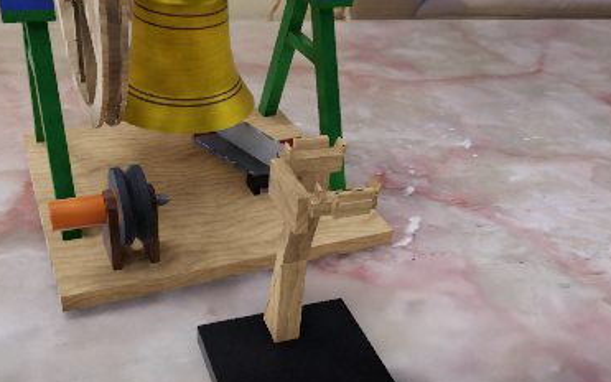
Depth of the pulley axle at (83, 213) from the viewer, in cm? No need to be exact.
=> 32 cm
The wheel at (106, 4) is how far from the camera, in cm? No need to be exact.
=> 29 cm
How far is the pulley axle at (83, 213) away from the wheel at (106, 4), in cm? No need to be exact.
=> 10 cm
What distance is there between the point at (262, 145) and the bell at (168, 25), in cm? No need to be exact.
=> 10 cm
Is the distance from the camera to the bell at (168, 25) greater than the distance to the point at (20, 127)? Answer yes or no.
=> no
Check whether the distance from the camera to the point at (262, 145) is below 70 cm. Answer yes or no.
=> yes
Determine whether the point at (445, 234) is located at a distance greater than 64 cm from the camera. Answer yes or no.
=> no
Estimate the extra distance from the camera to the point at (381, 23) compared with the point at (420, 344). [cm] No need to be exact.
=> 46 cm
